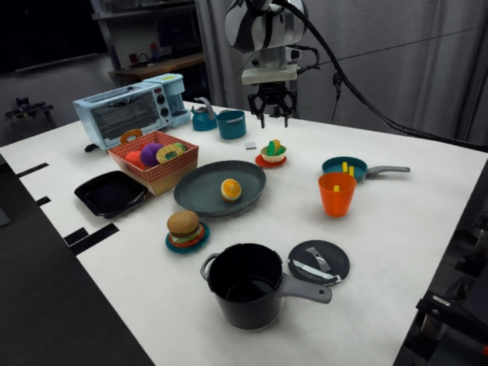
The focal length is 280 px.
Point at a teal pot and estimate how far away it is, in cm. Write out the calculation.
Position in the image: (227, 119)
Opposite edges: (218, 126), (245, 121)
Size in the image = √((245 − 218)² + (126 − 121)²) = 27 px
True size ≈ 10.7 cm
Distance = focal length × true size / size in the image = 280 × 10.7 / 27 = 111.0 cm
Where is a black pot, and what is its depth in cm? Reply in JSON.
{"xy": [233, 271], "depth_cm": 49.5}
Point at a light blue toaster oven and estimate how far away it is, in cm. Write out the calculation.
Position in the image: (145, 112)
Opposite edges: (84, 129), (182, 99)
Size in the image = √((182 − 84)² + (129 − 99)²) = 102 px
True size ≈ 45.8 cm
Distance = focal length × true size / size in the image = 280 × 45.8 / 102 = 125.7 cm
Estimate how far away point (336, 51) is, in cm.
143.7
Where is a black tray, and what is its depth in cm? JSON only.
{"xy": [120, 193], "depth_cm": 83.9}
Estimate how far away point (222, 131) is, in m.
1.064
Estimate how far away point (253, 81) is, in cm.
67.9
